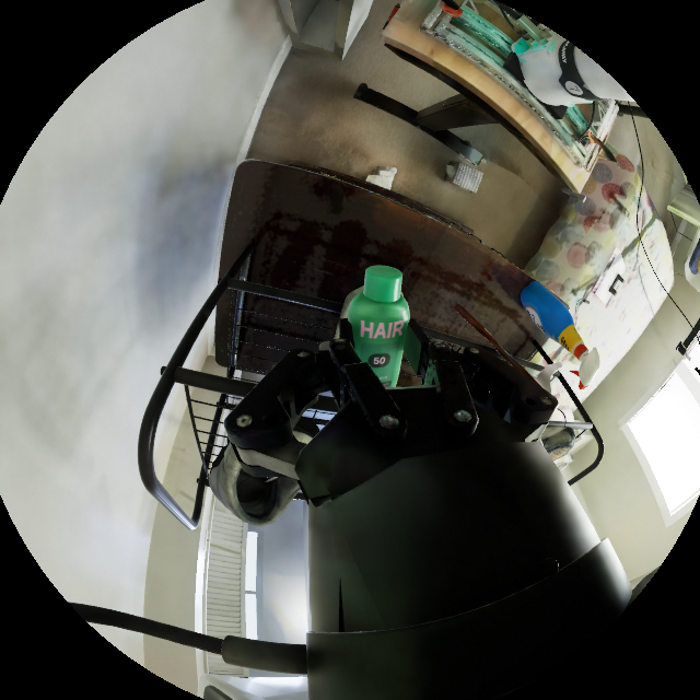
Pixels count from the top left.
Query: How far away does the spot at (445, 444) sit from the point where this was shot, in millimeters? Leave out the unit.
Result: 76
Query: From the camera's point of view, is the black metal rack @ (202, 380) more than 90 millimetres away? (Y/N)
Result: Y.
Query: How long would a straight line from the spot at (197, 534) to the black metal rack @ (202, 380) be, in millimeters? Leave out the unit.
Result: 1049
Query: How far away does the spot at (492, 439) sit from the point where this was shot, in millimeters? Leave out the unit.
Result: 76
